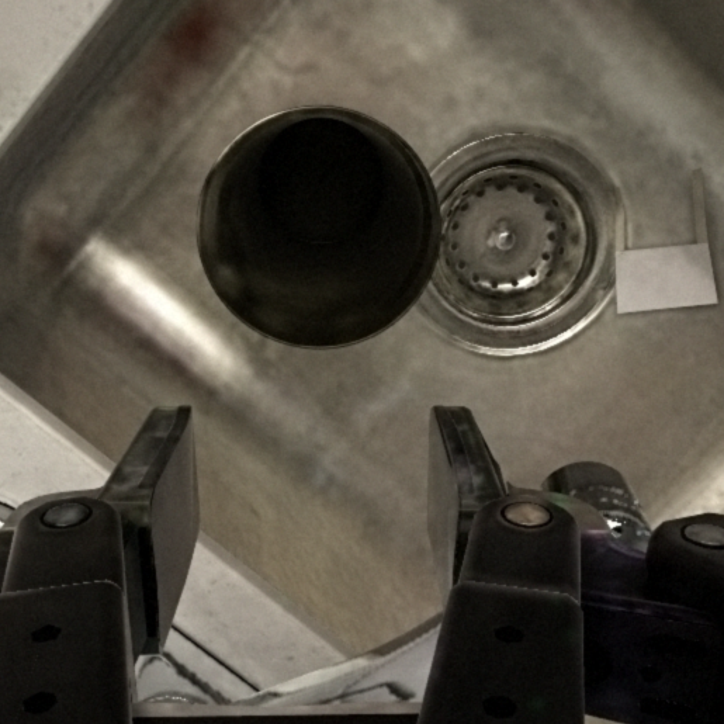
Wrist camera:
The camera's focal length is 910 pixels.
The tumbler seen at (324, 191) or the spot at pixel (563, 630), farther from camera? the tumbler seen at (324, 191)
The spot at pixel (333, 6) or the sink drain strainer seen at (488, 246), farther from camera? the sink drain strainer seen at (488, 246)
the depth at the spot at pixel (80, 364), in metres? ~0.414 m
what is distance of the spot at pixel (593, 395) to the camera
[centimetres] ~49.3 cm
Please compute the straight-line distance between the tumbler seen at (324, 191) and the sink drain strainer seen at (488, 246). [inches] ~4.0 in
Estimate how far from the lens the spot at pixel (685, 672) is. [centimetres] ~9.6 cm
